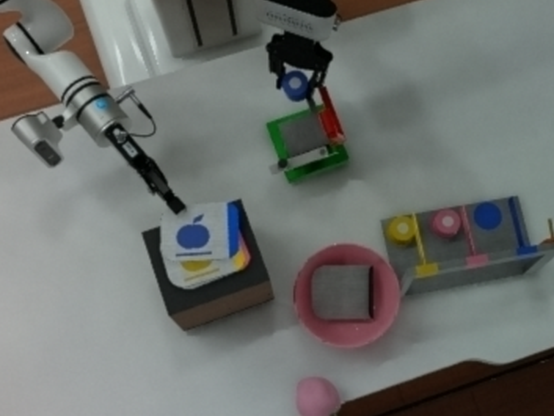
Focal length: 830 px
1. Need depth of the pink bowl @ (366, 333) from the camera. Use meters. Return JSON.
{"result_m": 1.18}
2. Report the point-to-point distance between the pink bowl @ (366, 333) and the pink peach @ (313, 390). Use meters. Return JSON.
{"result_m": 0.12}
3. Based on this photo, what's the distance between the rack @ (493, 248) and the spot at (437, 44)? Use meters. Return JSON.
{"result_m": 0.35}
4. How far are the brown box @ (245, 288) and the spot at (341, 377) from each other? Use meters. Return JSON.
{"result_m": 0.21}
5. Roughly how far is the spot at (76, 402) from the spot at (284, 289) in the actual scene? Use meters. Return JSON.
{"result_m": 0.34}
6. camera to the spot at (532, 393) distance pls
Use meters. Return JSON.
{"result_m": 1.88}
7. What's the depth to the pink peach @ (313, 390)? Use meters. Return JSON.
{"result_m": 1.12}
